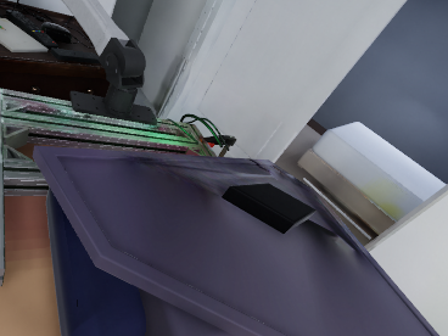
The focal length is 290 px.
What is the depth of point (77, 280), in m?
0.31
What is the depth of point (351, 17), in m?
1.51
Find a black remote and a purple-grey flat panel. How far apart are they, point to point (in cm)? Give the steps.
Black remote: pixel (43, 35), depth ≈ 95.8 cm
Purple-grey flat panel: pixel (180, 250), depth ≈ 31.6 cm
Difference in the image plane ≈ 73.6 cm
Depth difference = 95.8 − 31.6 = 64.2 cm
Straight-line distance = √(difference in the image plane² + depth difference²) = √(73.6² + 64.2²) = 97.7 cm
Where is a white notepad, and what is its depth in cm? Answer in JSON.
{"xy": [26, 42], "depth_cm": 90.2}
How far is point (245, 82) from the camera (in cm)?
194.8
